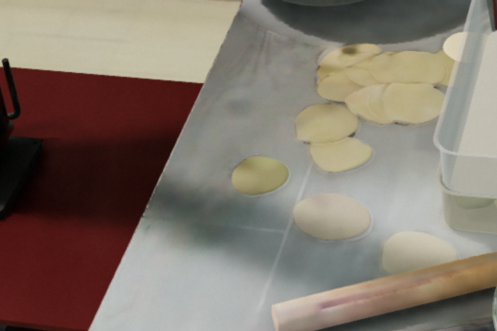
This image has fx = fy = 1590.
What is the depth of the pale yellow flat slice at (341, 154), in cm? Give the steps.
Real size ~ 5.9 cm
Edges: (311, 159), (371, 150)
Size in the image = sqrt((371 - 311)**2 + (159 - 150)**2) = 61 px
Depth = focal length * real size / size in the image = 1590 * 5.9 / 61 = 153.8 cm
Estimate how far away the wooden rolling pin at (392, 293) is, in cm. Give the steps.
Real size ~ 3.0 cm
Edges: (388, 276), (396, 310)
Size in the image = sqrt((396 - 388)**2 + (310 - 276)**2) = 35 px
Depth = focal length * real size / size in the image = 1590 * 3.0 / 35 = 136.3 cm
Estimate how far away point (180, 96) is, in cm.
243.4
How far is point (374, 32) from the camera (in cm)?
170.1
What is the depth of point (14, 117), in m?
2.349
